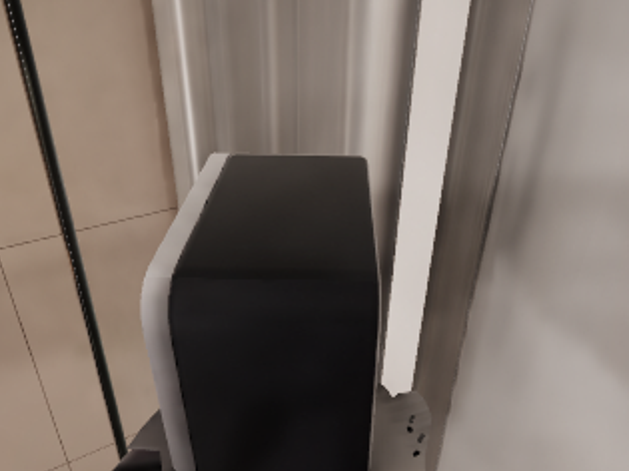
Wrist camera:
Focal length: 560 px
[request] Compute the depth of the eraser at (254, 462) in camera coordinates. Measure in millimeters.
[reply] Roughly 77 millimeters.
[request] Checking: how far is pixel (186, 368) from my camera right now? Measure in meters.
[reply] Roughly 0.069 meters.
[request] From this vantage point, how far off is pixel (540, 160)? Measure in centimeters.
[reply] 13.8 centimeters or so.
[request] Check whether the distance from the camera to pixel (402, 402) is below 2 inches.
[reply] no
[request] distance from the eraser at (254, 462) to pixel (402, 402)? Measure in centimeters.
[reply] Somewhere around 3.0 centimeters.
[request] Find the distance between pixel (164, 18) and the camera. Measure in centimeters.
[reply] It's about 12.5 centimeters away.
